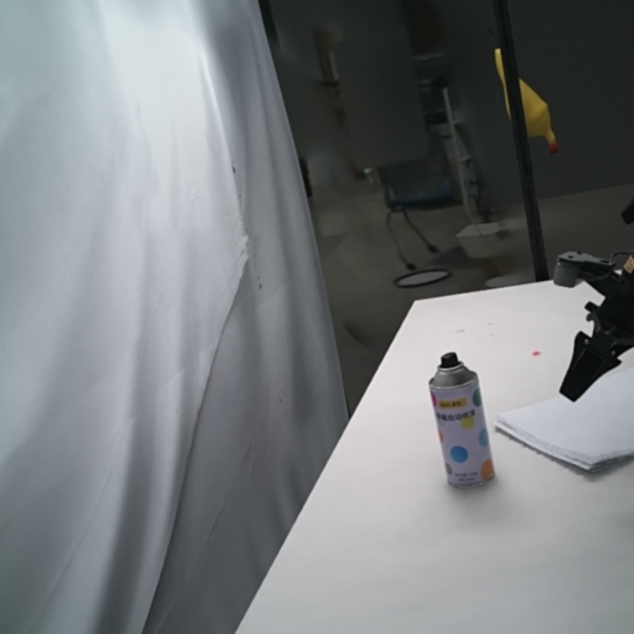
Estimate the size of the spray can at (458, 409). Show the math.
Real size ≈ 16.7 cm
Edges: (447, 353), (474, 488)
Size in the image = √((474 − 447)² + (488 − 353)²) = 138 px
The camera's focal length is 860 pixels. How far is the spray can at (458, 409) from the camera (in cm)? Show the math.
Distance from the camera = focal length × real size / size in the image = 860 × 16.7 / 138 = 104.1 cm
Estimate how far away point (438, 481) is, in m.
1.065
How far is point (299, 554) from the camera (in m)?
0.961
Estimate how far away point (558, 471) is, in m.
1.028
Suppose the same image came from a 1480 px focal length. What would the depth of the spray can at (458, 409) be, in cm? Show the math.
Distance from the camera = focal length × real size / size in the image = 1480 × 16.7 / 138 = 179.1 cm
